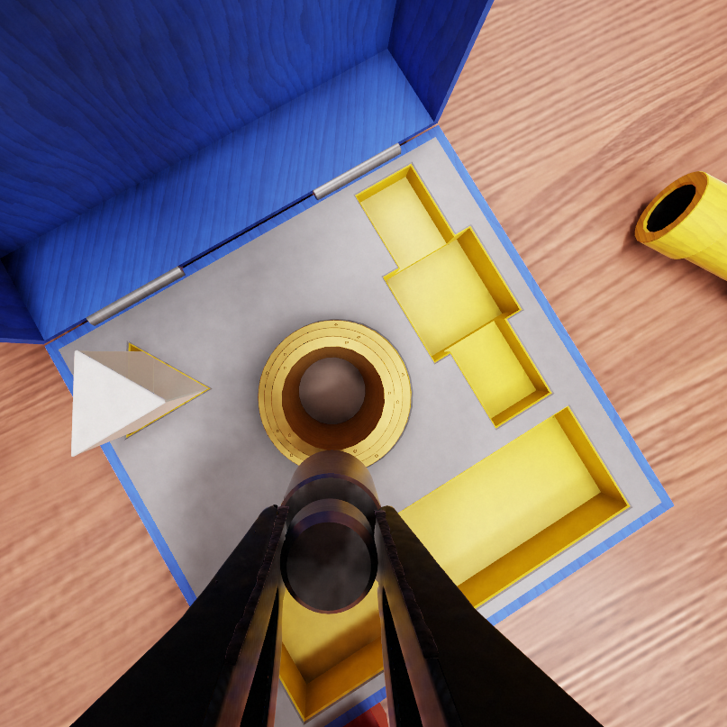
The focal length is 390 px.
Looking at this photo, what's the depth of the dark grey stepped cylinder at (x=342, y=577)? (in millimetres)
78
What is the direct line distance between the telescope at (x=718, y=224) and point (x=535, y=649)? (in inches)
7.7
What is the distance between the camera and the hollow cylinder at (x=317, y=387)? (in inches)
6.4
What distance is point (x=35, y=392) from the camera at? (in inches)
6.6
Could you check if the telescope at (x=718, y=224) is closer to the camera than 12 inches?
yes
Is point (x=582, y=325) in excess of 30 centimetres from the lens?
no
